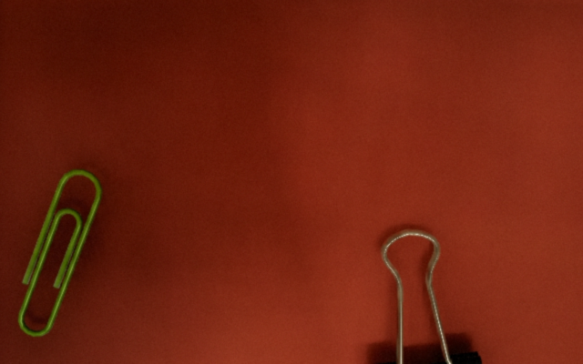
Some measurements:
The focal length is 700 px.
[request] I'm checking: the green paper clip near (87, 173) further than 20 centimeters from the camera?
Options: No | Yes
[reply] No
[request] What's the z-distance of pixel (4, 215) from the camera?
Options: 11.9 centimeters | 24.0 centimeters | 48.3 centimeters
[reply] 11.9 centimeters
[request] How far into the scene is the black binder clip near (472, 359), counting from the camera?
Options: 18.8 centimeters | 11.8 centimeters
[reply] 11.8 centimeters
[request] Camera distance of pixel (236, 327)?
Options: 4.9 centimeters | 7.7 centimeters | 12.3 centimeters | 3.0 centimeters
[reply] 12.3 centimeters
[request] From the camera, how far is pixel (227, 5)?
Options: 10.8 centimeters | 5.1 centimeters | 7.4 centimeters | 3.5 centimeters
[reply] 10.8 centimeters
